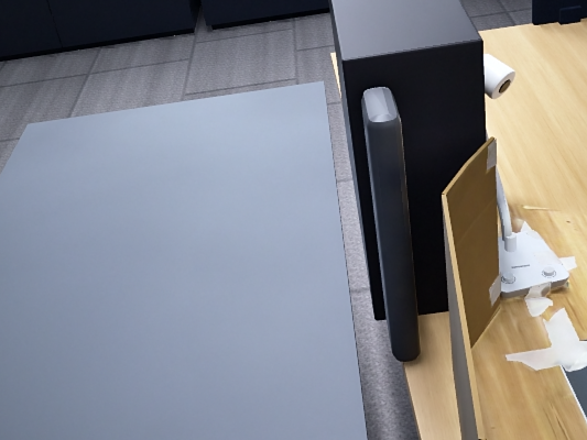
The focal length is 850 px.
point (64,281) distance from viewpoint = 1.16 metres
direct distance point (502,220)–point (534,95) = 0.47 metres
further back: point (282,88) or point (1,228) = Point (282,88)
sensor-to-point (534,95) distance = 1.41 metres
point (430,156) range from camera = 0.87 metres
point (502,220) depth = 1.02 metres
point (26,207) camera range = 1.35 metres
